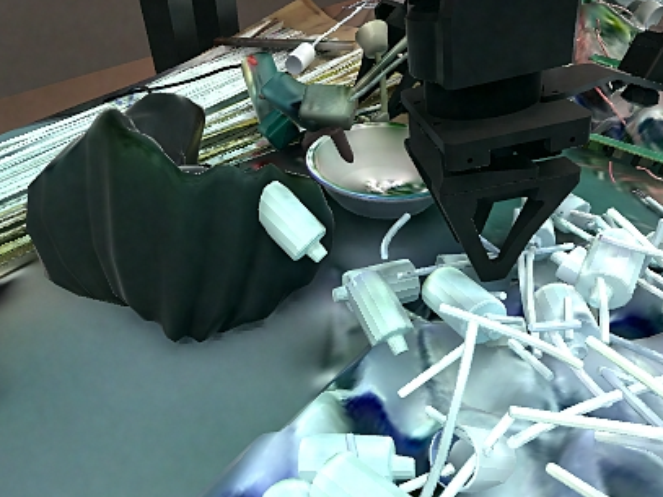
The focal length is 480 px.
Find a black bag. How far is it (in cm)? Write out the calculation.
Pixel: (82, 222)
Endpoints: (62, 151), (285, 298)
Span in the image = sqrt((285 - 62)^2 + (298 - 151)^2) = 267 px
Actual span: about 17.4 cm
Distance = focal length * actual span / span in the image = 480 * 17.4 / 267 = 31.3 cm
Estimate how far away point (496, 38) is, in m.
0.203
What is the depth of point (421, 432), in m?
0.243
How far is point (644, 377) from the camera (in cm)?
18.2
